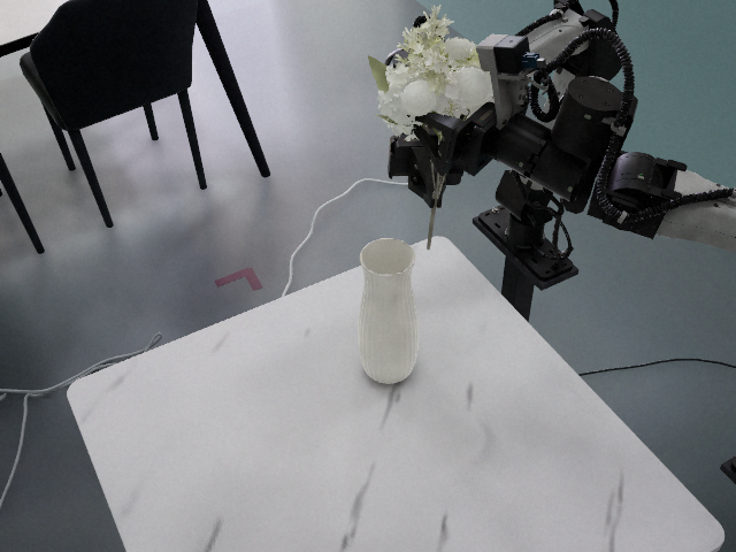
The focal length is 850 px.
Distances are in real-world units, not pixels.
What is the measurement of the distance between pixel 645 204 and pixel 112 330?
1869 millimetres

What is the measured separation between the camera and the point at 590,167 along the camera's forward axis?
0.88 metres

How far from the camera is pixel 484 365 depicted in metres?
1.36

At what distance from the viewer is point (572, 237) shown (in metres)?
2.64

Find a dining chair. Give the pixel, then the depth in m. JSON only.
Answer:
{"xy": [63, 59], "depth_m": 2.191}

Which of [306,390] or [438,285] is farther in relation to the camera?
[438,285]

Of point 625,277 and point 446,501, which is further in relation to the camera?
point 625,277

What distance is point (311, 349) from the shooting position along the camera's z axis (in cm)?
138.8

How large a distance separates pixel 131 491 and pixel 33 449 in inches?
42.74

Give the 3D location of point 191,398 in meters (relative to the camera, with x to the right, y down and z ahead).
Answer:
(-0.274, 0.190, 1.322)

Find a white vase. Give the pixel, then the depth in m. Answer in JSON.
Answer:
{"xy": [381, 361], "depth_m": 1.283}

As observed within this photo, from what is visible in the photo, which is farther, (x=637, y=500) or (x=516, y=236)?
(x=516, y=236)

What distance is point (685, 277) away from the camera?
250.7 cm

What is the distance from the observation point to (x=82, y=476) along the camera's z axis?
2.10 meters

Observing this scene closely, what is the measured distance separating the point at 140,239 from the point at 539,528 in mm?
1863

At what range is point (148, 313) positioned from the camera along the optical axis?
97.16 inches

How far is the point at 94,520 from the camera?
2.01 m

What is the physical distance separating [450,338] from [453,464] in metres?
0.24

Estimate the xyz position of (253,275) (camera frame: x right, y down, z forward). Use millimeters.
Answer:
(-344, -2, 2563)
